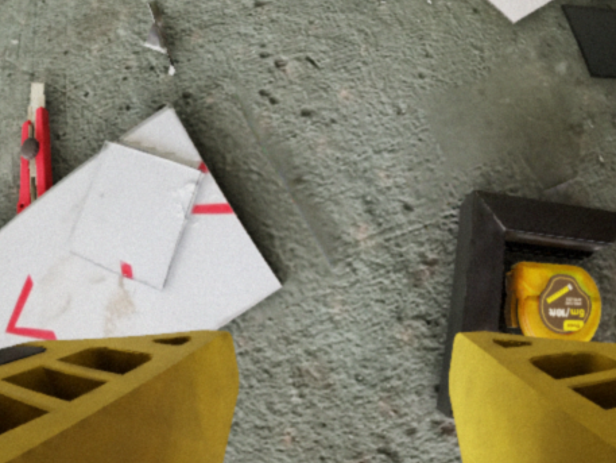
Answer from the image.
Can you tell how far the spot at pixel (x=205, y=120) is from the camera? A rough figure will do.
around 0.33 metres
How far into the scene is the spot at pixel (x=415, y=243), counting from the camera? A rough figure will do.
around 0.30 metres
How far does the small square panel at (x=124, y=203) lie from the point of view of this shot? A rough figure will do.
around 0.30 metres
